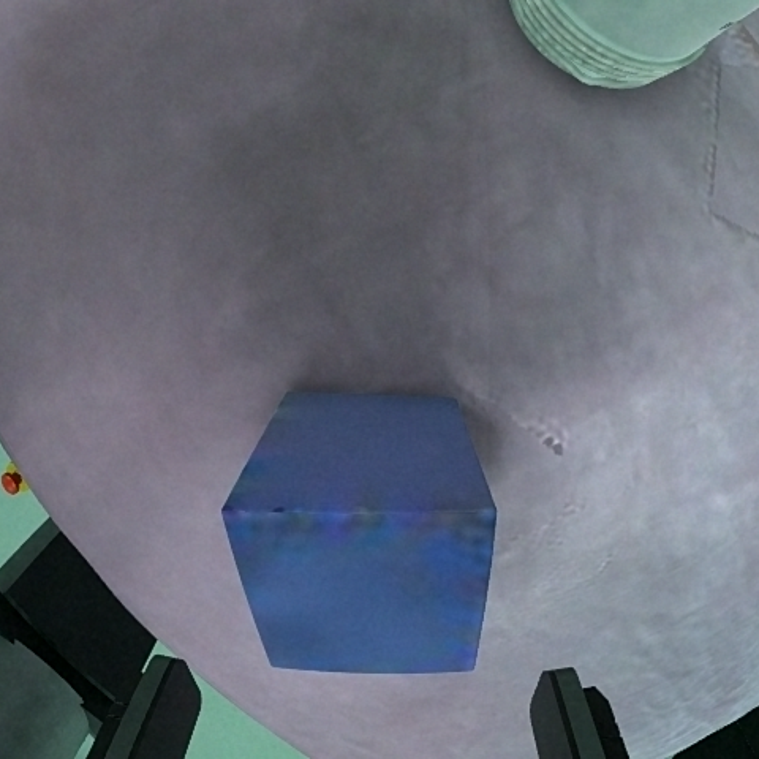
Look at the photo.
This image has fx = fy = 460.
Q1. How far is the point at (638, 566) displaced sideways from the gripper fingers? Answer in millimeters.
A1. 139 mm right.

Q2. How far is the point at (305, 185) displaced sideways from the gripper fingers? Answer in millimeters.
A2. 24 mm left.

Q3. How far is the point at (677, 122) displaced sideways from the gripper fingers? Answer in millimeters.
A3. 122 mm right.

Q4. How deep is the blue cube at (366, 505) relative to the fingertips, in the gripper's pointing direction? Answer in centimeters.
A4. ~2.4 cm.

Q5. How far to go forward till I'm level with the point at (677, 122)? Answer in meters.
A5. ~0.098 m.

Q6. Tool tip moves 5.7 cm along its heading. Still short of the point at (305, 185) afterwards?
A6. Yes.

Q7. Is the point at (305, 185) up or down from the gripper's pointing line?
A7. Up.

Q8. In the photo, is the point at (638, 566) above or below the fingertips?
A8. Above.

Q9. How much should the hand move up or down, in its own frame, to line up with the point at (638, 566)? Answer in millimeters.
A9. 63 mm down.

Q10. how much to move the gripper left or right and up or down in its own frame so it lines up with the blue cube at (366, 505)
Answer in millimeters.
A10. 1 mm right, 38 mm up.

